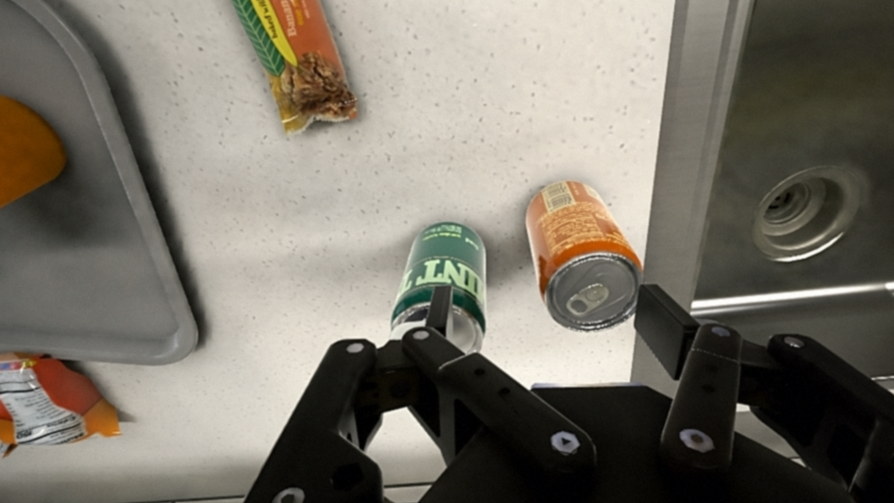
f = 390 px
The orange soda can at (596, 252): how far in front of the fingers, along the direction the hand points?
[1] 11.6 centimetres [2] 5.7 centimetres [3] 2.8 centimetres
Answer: 3
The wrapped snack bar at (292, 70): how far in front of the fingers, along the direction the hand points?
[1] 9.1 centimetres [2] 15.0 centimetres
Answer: 1
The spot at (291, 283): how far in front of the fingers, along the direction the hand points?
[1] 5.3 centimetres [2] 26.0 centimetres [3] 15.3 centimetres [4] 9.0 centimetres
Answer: 3
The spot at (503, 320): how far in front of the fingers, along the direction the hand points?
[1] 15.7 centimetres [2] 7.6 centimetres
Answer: 1
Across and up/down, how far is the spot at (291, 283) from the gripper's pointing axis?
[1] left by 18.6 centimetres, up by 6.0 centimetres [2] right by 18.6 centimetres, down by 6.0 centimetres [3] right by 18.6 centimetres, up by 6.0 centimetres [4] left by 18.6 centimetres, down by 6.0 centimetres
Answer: 4
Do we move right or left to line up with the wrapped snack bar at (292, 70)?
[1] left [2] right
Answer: 1
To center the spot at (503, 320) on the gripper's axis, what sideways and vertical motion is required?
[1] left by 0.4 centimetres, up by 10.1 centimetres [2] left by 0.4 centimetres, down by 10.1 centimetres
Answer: 2
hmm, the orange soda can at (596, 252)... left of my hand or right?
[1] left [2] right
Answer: 2
